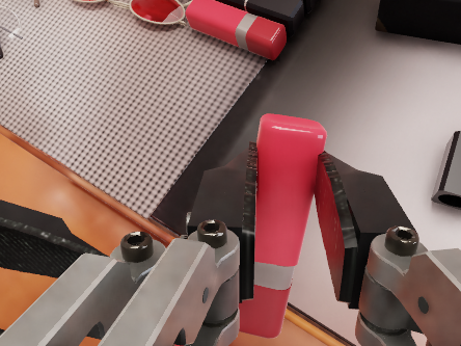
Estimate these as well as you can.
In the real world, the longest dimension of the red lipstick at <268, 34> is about 3.6 centimetres.
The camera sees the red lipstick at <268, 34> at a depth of 26.8 centimetres.
